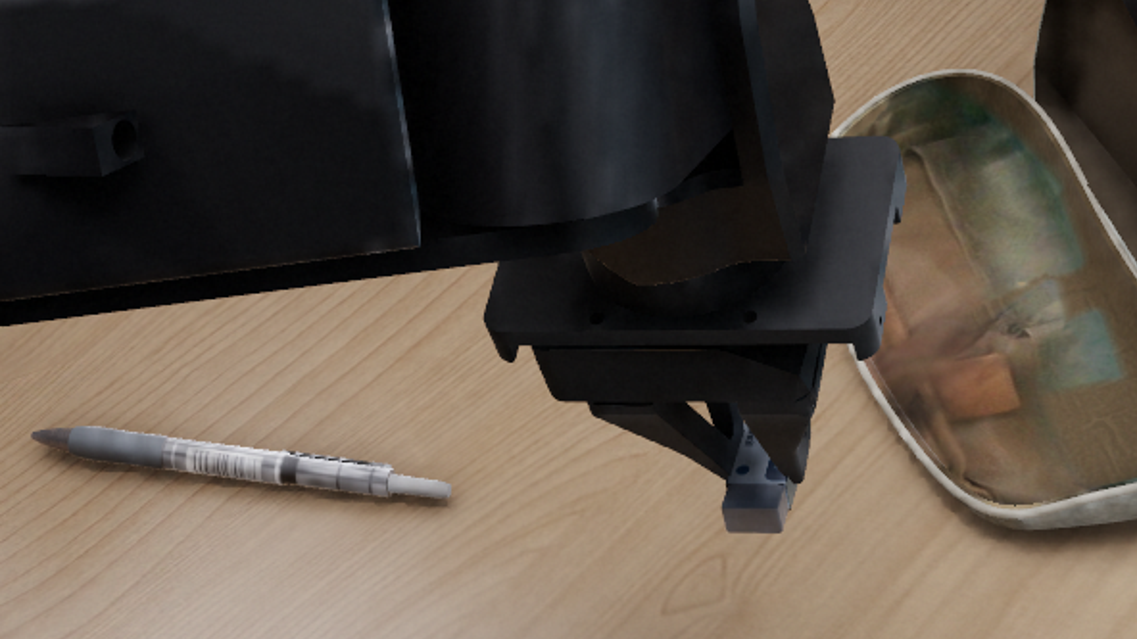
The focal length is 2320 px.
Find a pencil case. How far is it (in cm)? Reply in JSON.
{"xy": [1126, 248], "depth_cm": 80.2}
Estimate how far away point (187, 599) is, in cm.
72.9
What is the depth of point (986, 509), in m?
0.73
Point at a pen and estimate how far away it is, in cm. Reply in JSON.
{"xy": [120, 453], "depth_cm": 76.8}
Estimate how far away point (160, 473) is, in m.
0.77
